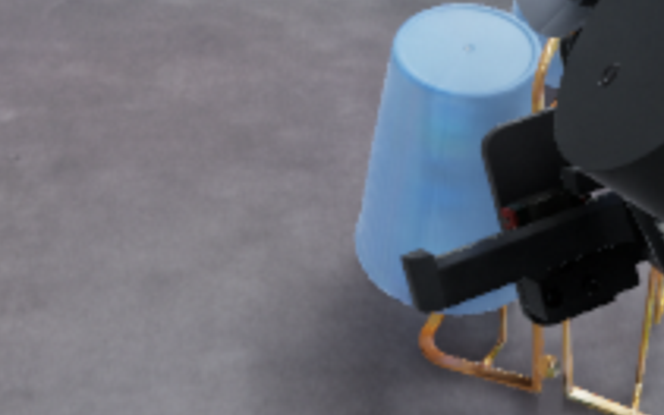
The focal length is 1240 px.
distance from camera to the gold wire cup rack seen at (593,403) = 51.2 centimeters
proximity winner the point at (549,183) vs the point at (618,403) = the point at (549,183)
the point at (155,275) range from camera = 59.3 centimeters
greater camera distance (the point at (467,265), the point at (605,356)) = the point at (605,356)
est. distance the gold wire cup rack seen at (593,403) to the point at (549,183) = 18.7 centimeters
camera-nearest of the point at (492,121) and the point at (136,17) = the point at (492,121)
